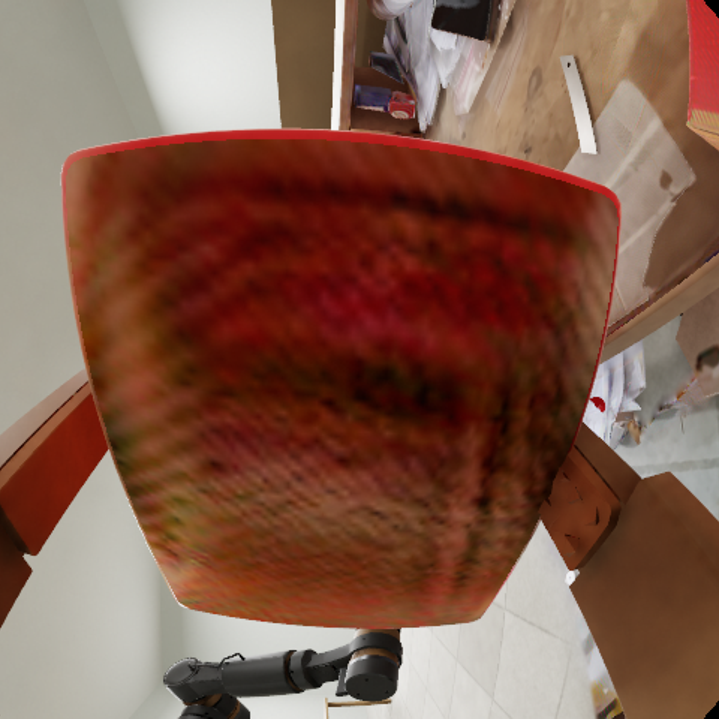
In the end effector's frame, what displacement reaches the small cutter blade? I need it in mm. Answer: 197 to the right, 148 up, 184 forward
